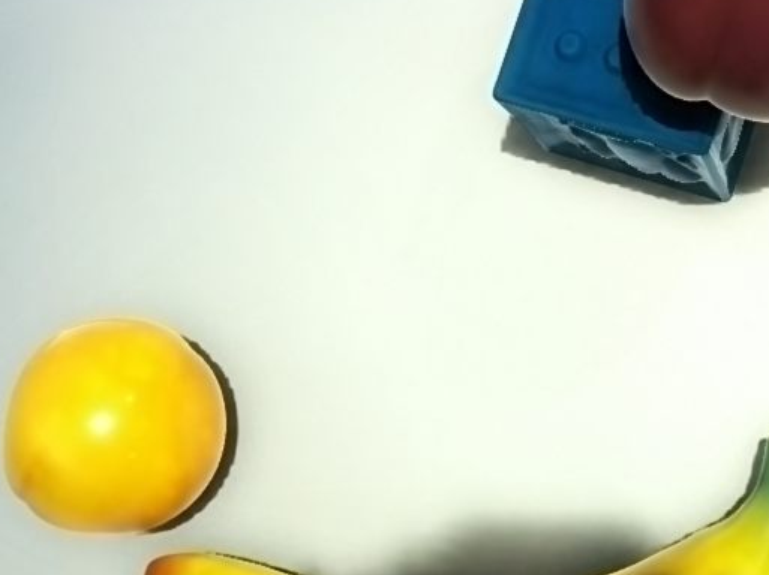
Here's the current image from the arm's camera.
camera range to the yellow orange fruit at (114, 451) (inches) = 12.1
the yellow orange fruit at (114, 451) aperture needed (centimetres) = 5.8
